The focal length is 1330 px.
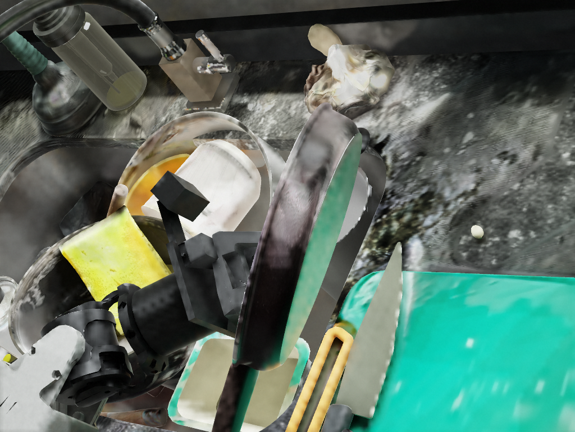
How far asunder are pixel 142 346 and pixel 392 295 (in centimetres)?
22.8

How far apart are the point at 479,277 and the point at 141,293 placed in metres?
0.279

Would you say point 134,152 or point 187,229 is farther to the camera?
point 134,152

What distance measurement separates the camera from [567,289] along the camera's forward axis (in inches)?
41.29

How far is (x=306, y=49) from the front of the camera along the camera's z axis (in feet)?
4.535

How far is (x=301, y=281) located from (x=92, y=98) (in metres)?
0.733

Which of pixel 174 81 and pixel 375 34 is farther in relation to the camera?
pixel 174 81

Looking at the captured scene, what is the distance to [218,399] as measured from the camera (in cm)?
127.6

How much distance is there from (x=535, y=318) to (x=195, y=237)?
0.904 ft

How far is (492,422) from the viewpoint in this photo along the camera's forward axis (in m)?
1.016

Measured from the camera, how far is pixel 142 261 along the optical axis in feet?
4.354

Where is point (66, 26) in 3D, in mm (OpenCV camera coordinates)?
(-237, -203, 1429)

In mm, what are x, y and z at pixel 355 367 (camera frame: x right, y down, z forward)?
(57, 126, 1111)

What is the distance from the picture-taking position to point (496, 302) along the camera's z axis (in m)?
1.079

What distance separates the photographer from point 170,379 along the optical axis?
133.5 centimetres

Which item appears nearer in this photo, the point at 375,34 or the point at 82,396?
the point at 82,396

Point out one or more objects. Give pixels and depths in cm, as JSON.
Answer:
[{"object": "clear bottle", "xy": [99, 64], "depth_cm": 147.0}, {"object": "kitchen knife", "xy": [374, 347], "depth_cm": 111.2}]

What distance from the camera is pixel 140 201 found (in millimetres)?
1428
